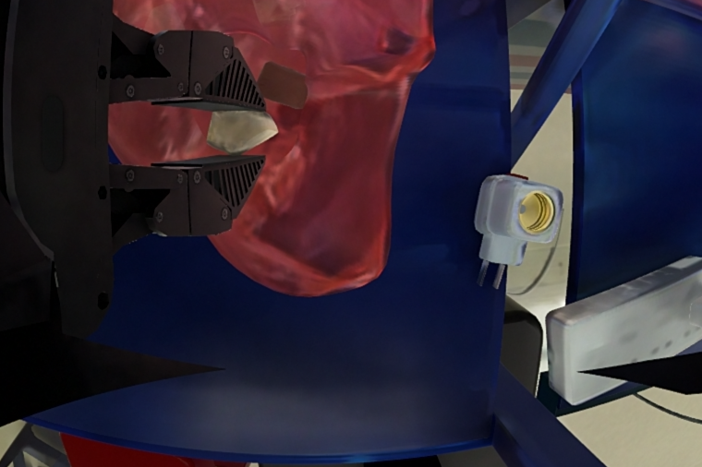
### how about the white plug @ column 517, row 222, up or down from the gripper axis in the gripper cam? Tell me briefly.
Down, in the camera frame.

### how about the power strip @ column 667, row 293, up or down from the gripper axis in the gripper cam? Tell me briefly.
Down, in the camera frame.

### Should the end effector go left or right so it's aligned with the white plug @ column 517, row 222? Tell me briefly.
Right, judging by the image.

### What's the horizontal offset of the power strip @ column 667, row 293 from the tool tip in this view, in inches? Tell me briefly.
11.8 inches to the right or so.

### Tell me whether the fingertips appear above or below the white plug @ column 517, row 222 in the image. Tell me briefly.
In the image, the fingertips are above the white plug @ column 517, row 222.

